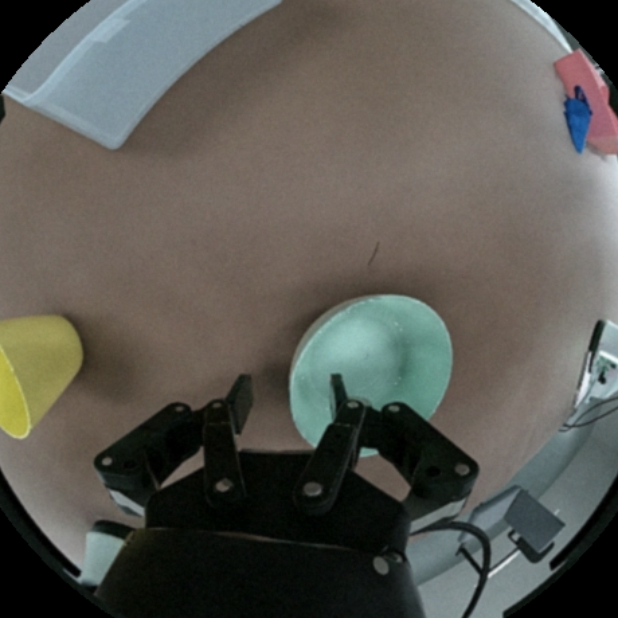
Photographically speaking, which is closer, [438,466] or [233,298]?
[438,466]

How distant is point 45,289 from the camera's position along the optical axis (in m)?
0.135

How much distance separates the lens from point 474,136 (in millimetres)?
188

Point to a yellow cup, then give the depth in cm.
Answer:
[30, 371], 8.1 cm

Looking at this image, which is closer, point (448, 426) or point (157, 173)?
point (157, 173)

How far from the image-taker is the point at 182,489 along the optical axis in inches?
2.45

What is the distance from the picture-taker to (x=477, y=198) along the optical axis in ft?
0.658

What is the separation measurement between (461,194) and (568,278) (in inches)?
12.11

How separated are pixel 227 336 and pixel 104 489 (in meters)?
0.264

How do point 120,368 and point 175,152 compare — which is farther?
point 120,368

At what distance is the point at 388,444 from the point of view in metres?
0.105

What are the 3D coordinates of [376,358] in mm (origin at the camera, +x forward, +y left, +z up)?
(199, -54, -40)

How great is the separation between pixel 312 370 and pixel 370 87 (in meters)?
0.244

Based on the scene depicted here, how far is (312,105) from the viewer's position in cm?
15.6

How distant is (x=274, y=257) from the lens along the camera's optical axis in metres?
0.174

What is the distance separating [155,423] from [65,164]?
0.720ft

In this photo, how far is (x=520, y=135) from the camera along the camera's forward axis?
0.201 meters

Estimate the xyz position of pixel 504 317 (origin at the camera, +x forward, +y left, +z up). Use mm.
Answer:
(237, -225, -12)
